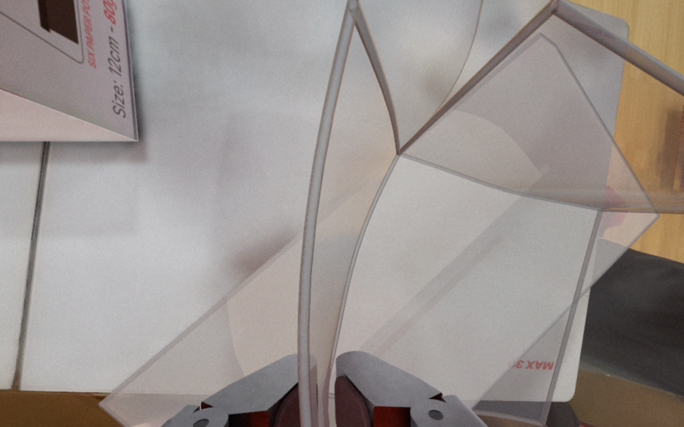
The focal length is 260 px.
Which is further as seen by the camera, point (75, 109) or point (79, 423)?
point (79, 423)

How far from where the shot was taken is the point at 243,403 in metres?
0.10

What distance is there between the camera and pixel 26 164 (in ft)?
0.67

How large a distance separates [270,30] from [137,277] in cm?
24.7

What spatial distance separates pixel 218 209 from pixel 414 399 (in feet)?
0.67

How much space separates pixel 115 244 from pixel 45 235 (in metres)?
0.05

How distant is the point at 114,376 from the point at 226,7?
13.16 inches

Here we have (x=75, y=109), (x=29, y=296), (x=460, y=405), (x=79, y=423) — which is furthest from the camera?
(x=79, y=423)

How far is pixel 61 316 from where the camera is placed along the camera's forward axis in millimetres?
213

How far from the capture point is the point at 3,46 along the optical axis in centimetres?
12.1

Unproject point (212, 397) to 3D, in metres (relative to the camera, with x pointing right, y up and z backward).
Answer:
(-0.053, -0.076, -0.106)

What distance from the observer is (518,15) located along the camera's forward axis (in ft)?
0.90

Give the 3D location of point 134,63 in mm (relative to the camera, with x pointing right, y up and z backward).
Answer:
(-174, 126, -216)

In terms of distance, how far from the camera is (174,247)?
22.5cm

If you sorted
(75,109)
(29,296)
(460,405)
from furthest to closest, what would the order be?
(29,296) > (75,109) > (460,405)

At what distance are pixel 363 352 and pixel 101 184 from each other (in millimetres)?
246

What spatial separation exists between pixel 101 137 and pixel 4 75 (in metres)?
0.08

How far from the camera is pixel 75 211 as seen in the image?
0.696ft

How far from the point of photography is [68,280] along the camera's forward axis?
0.21 metres

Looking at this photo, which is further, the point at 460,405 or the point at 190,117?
the point at 190,117

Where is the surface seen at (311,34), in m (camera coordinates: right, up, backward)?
(-0.028, 0.166, -0.239)

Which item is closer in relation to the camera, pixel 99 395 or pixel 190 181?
pixel 190 181

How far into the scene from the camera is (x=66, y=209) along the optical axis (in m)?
0.21
